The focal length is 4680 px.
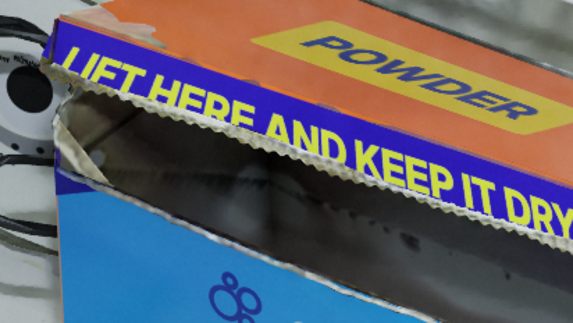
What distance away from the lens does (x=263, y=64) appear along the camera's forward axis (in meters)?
2.136

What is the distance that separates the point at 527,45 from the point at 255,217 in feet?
1.393

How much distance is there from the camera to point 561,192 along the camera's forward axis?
2059 mm

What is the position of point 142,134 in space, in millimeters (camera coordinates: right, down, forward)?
(-69, -13, 2247)

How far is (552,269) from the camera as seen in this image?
7.426 ft

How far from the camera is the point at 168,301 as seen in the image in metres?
2.202

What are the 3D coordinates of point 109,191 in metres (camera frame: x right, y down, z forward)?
(-0.083, 0.014, 2.187)

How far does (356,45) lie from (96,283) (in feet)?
0.559

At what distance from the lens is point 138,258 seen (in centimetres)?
220.0

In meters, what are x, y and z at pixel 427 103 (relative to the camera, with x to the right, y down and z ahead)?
(0.064, -0.026, 2.127)

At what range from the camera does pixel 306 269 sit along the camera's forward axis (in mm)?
2140

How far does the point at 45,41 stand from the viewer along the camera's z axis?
2361mm

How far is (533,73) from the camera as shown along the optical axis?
7.220 feet

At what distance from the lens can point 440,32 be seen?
7.324ft
